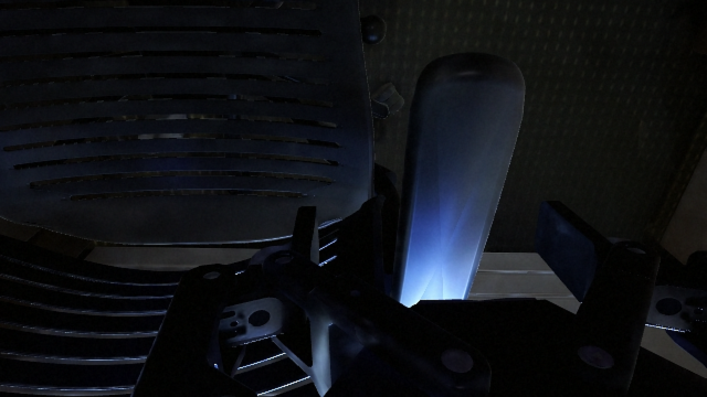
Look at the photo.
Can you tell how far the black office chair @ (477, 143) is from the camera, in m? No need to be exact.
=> Approx. 0.20 m.
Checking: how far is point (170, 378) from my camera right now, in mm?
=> Approx. 76 mm.
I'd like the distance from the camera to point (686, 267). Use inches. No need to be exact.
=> Approx. 5 in.
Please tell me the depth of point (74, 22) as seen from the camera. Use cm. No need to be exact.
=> Approx. 44 cm.
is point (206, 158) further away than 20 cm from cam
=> Yes.
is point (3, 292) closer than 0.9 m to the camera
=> Yes.
